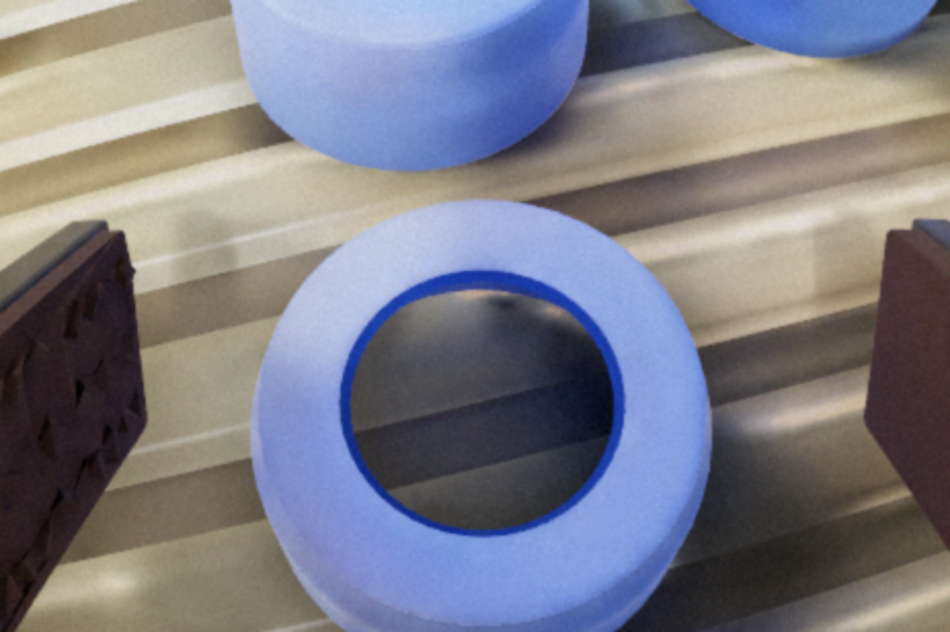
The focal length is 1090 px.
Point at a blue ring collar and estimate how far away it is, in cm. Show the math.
Location: (388, 581)
Endpoints: (277, 539), (689, 333)
Span in the image = √((689 - 277)² + (539 - 333)²) = 461 px
Real span ≈ 4.0 cm
Distance from the camera = focal length × real span / span in the image = 1090 × 4.0 / 461 = 9.5 cm
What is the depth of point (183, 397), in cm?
11.7
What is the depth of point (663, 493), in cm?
9.0
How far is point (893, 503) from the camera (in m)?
0.113
